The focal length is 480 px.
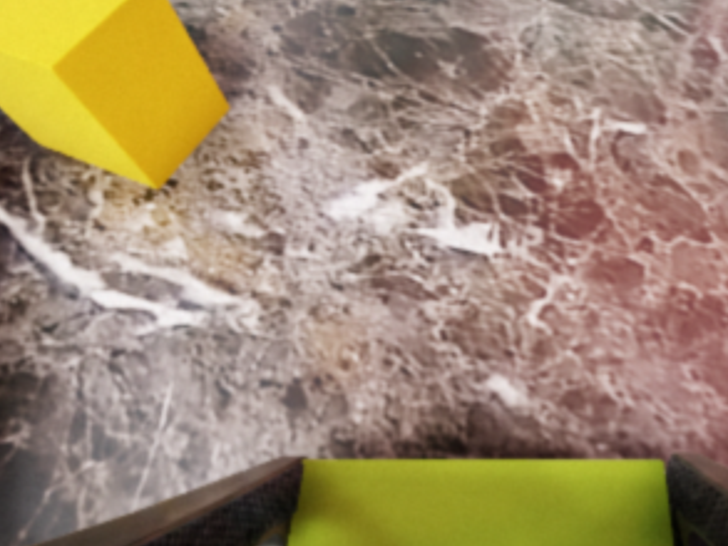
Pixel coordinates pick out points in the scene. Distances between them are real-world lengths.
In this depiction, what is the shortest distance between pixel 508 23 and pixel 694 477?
0.147 metres

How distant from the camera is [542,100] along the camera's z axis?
141 millimetres

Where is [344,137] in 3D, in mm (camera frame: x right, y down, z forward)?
(0, -32, 149)

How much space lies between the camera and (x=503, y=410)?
9.3 cm

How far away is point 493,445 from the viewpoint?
0.089m

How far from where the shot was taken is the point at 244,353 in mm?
117

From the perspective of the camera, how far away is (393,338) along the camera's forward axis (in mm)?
109

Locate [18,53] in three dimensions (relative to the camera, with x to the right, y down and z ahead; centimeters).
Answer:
(-6.0, -3.7, 13.1)

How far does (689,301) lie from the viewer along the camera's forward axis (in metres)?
0.095

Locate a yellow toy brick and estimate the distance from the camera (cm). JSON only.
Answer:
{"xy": [105, 53], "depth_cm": 13.5}

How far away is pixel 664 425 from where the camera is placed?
0.265ft

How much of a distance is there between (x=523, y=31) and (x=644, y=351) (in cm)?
10.9

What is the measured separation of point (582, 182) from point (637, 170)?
0.015m

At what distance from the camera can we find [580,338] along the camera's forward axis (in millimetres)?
97

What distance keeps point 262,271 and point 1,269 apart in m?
0.061
